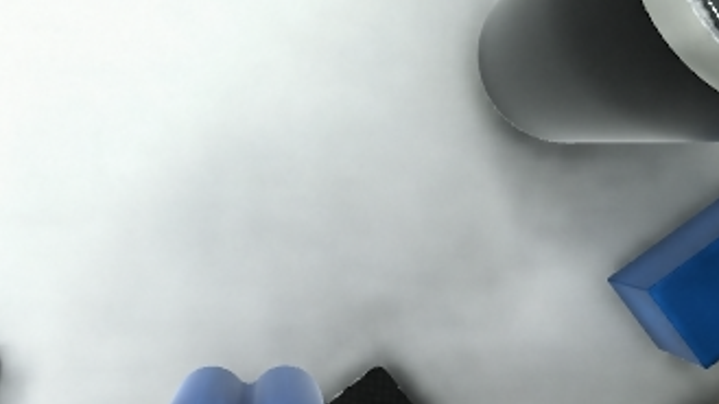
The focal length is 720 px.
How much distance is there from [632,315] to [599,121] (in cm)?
10.7

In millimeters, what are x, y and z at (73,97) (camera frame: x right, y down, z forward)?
(-103, -38, 247)

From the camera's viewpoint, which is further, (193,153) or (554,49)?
(193,153)

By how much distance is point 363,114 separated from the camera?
25.7 centimetres

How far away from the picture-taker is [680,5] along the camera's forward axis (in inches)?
4.73

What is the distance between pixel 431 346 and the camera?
26.0cm

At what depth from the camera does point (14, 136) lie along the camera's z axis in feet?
0.81

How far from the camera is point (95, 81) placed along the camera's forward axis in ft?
0.81

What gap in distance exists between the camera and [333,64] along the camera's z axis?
25.5 cm

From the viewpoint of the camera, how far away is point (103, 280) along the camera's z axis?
0.818ft

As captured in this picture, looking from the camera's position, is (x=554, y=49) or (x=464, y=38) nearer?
(x=554, y=49)

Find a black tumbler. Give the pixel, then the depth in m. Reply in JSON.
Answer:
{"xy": [556, 36], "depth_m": 0.169}

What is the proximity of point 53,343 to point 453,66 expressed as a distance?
0.566 ft

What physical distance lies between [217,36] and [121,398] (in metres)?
0.13

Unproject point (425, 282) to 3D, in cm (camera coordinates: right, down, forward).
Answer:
(2.2, 2.8, 26.0)

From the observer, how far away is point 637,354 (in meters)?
0.27

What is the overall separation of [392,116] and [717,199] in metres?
0.12
